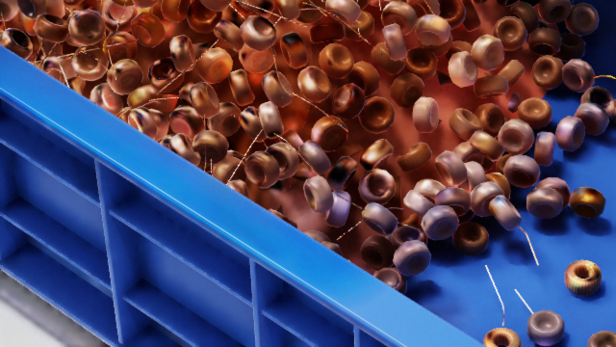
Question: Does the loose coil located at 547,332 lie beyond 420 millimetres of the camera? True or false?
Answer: true

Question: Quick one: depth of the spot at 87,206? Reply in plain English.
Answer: I'd estimate 684 millimetres.

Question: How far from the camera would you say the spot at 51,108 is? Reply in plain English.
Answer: Around 644 millimetres.

